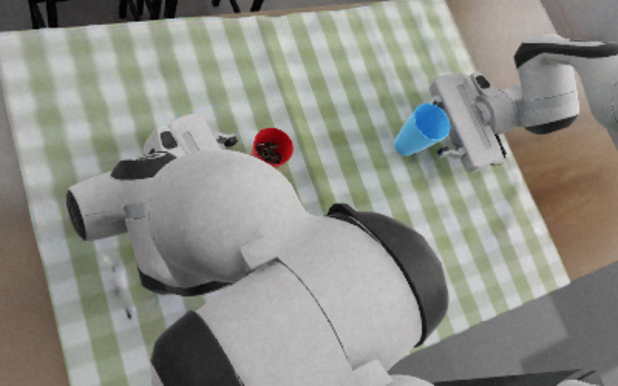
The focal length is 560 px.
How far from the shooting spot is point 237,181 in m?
0.397

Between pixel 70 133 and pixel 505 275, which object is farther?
pixel 505 275

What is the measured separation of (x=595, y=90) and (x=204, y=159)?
0.664 meters

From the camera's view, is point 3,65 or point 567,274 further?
point 567,274

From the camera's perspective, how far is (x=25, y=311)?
798 mm

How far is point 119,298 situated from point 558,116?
81.3 cm

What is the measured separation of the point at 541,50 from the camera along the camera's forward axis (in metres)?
0.979

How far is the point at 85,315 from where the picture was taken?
81.8 centimetres

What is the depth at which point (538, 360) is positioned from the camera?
1.940 metres

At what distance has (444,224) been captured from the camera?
1.077 meters

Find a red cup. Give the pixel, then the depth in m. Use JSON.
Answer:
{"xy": [277, 135], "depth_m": 0.945}

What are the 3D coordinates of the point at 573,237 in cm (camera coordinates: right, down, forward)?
(56.7, 9.4, 118.0)

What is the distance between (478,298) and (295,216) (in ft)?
2.408

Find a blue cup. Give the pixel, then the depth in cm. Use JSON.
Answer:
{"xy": [422, 130], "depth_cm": 108.3}

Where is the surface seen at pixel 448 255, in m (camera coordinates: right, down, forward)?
(0.265, 0.119, 1.056)

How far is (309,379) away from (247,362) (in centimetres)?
3.9

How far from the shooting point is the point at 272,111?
103.6 centimetres

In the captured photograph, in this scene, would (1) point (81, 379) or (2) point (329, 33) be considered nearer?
(1) point (81, 379)

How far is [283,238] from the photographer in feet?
1.317
